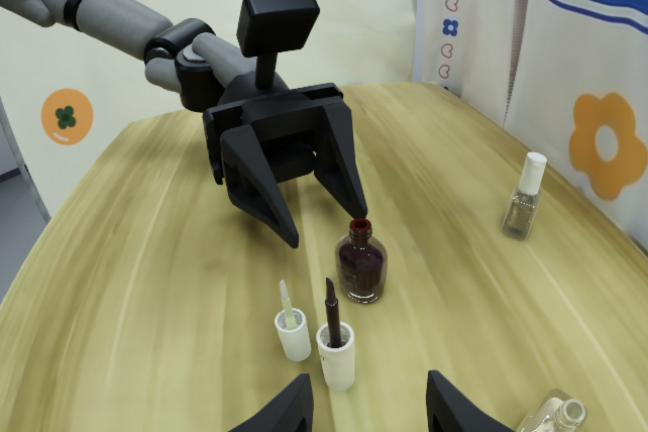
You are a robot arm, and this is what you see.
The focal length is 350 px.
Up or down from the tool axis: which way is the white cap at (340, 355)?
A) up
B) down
B) down
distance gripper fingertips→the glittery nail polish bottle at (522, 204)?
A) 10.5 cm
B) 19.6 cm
B) 19.6 cm
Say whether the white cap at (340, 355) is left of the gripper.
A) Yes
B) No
A) Yes
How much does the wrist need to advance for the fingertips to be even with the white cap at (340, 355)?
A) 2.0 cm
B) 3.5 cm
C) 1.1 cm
B) 3.5 cm
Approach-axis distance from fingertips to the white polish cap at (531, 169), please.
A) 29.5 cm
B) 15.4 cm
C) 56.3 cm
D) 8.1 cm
B) 15.4 cm
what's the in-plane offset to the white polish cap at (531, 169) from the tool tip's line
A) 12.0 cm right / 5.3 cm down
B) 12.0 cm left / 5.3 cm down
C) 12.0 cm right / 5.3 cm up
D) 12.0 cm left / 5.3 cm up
C) 12.0 cm right / 5.3 cm up
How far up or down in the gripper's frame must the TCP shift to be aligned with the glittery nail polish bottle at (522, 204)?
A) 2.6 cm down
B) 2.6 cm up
B) 2.6 cm up
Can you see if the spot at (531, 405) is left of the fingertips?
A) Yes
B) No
B) No
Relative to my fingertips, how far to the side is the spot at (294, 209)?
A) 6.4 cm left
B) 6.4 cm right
A) 6.4 cm left
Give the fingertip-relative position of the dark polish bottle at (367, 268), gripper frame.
0.1 cm left / 0.1 cm up / 9.1 cm forward
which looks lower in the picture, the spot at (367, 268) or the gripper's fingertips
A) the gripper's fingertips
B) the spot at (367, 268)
A) the gripper's fingertips
